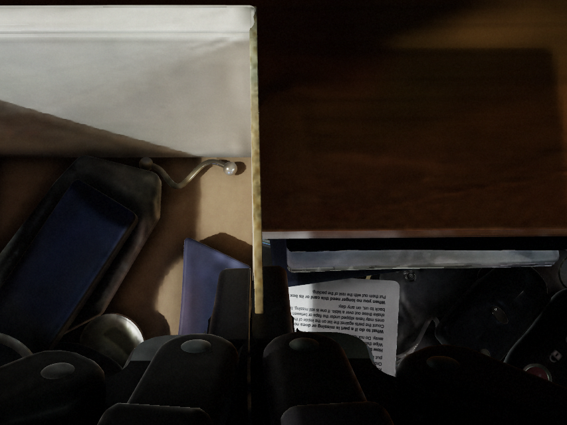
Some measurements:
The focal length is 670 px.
Question: Is the dark blue rounded rectangle near (x=102, y=216) farther from the camera than the spot at pixel (x=31, y=56)? Answer yes or no.
Answer: yes

Question: The dark blue rounded rectangle near (x=102, y=216) from the wavy metallic rod near (x=147, y=165), distance? No need to be exact. Use a full sentence.
Answer: Measured point to point, the dark blue rounded rectangle near (x=102, y=216) and the wavy metallic rod near (x=147, y=165) are 2 cm apart.

Question: Which has more distance from the camera: the wavy metallic rod near (x=147, y=165) or the spot at pixel (x=377, y=116)? Use a full sentence.
Answer: Measured from the camera, the farther of the spot at pixel (x=377, y=116) and the wavy metallic rod near (x=147, y=165) is the spot at pixel (x=377, y=116).

Question: From the spot at pixel (x=129, y=181), how far is the spot at pixel (x=22, y=333)? No need to be exact. Use a full sentence.
Answer: From the spot at pixel (x=129, y=181) to the spot at pixel (x=22, y=333) it is 5 cm.

Question: Is it the spot at pixel (x=129, y=181) or the spot at pixel (x=293, y=214) that's farther from the camera? Use a full sentence.
Answer: Measured from the camera, the farther of the spot at pixel (x=129, y=181) and the spot at pixel (x=293, y=214) is the spot at pixel (x=293, y=214).

Question: depth check: the spot at pixel (x=248, y=169) beyond the spot at pixel (x=536, y=122)? Answer yes or no.
Answer: no

Question: Can you tell how far the spot at pixel (x=22, y=333) is from the camera? No need to be exact. Use a full sentence.
Answer: The depth at the spot at pixel (x=22, y=333) is 18 cm.

